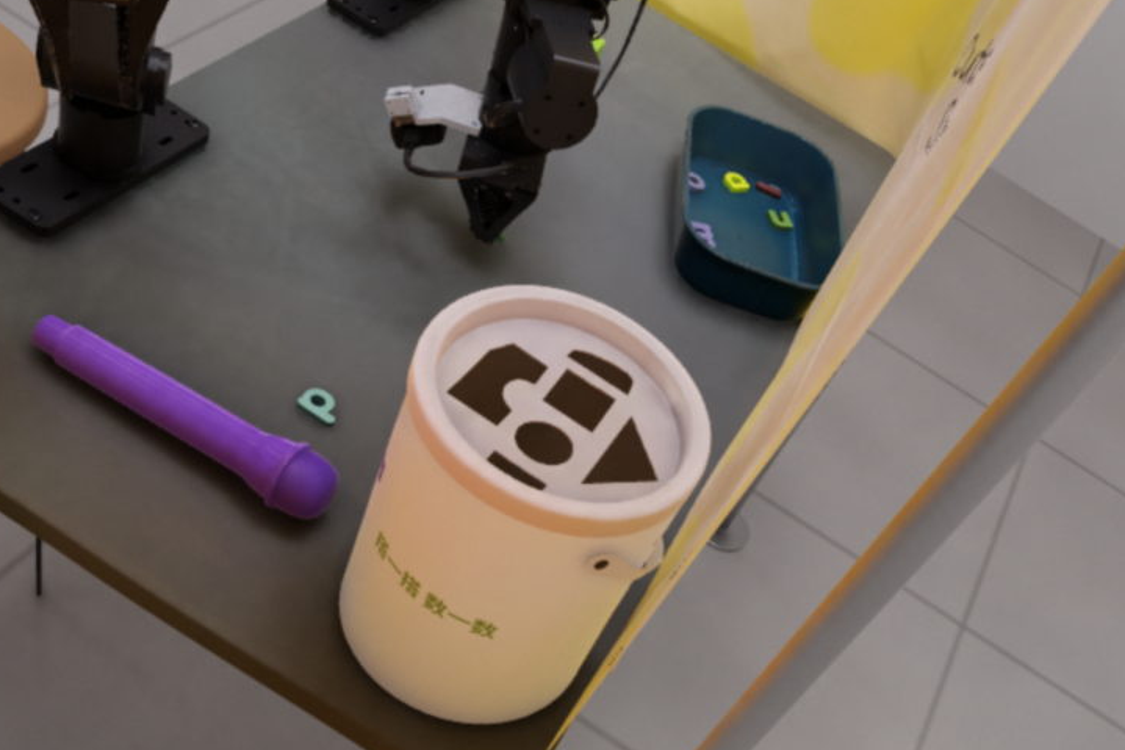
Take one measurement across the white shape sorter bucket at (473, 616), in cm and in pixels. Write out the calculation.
Real size ≈ 16.5 cm
Edges: (359, 530), (602, 630)
Size in pixels = √((602 − 359)² + (630 − 530)²) = 263 px
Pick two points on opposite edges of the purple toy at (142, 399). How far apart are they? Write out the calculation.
Real size ≈ 24.3 cm
Edges: (32, 342), (332, 498)
Size in pixels = √((332 − 32)² + (498 − 342)²) = 338 px
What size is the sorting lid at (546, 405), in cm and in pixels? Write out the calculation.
Real size ≈ 17.7 cm
Edges: (418, 341), (697, 481)
Size in pixels = √((697 − 418)² + (481 − 341)²) = 312 px
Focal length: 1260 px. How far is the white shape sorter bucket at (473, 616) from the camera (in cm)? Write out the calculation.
Depth = focal length × real size ÷ size in pixels = 1260 × 16.5 ÷ 263 = 79.0 cm
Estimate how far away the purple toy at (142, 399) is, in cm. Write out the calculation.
Depth = focal length × real size ÷ size in pixels = 1260 × 24.3 ÷ 338 = 90.6 cm
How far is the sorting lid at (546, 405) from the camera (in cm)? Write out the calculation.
Depth = focal length × real size ÷ size in pixels = 1260 × 17.7 ÷ 312 = 71.5 cm
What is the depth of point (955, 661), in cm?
209.3
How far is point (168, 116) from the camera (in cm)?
106.8
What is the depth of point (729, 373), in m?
1.151
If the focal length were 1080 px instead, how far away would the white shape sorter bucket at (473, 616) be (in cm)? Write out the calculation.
Depth = focal length × real size ÷ size in pixels = 1080 × 16.5 ÷ 263 = 67.8 cm
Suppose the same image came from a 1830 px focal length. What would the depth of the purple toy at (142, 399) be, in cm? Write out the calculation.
Depth = focal length × real size ÷ size in pixels = 1830 × 24.3 ÷ 338 = 131.6 cm
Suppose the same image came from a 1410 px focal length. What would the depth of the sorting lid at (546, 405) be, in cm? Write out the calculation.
Depth = focal length × real size ÷ size in pixels = 1410 × 17.7 ÷ 312 = 80.0 cm
